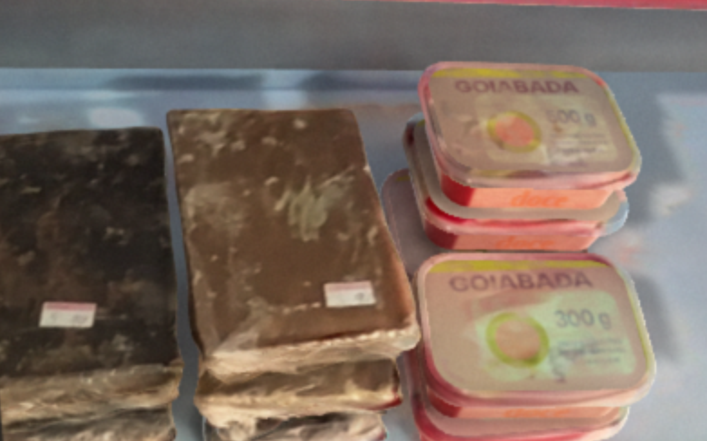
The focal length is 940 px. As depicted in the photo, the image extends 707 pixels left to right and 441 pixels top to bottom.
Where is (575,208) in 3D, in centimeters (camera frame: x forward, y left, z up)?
(50.6, -12.1, 0.6)

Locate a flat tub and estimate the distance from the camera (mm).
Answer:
(503, 308), 460 mm

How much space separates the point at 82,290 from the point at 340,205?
120 millimetres

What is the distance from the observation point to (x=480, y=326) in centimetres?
45.2

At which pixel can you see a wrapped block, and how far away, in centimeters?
(111, 300), 39.6 centimeters

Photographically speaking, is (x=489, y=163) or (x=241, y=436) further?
(x=489, y=163)

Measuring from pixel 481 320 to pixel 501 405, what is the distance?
0.04m

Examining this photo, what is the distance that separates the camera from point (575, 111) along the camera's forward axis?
49.7 cm

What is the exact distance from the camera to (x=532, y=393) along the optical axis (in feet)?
1.41

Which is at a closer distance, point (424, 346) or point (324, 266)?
point (324, 266)

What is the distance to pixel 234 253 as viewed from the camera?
409mm

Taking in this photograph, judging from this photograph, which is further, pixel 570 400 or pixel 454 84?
pixel 454 84

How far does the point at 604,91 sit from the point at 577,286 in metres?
0.11

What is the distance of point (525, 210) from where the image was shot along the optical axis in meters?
0.50

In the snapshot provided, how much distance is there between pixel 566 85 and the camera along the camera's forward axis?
50.9 cm

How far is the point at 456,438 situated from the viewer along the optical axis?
17.91 inches

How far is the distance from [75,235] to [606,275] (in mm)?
262

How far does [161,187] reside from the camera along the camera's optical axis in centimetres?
43.9

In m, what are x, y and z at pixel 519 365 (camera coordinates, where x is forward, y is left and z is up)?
(0.441, -0.079, -0.069)
